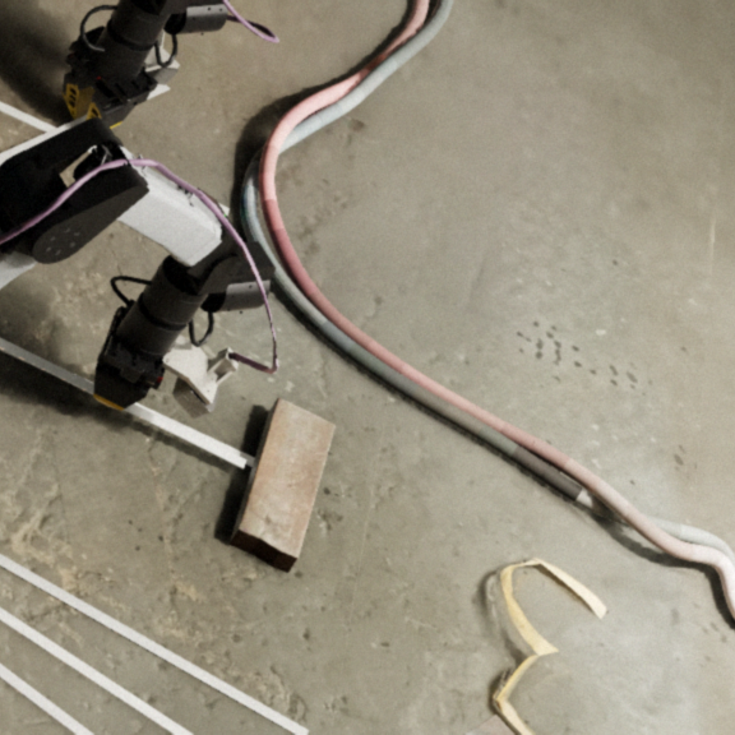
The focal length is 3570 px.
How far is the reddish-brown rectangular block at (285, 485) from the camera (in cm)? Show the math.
Real size ≈ 7.3 cm
Edge pixels: (250, 475), (316, 495)
Size in the image = √((316 − 250)² + (495 − 475)²) = 69 px
Depth = focal length × real size ÷ size in the image = 3570 × 7.3 ÷ 69 = 377.7 cm
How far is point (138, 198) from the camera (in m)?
3.38
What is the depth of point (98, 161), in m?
3.40
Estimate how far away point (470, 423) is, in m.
3.98
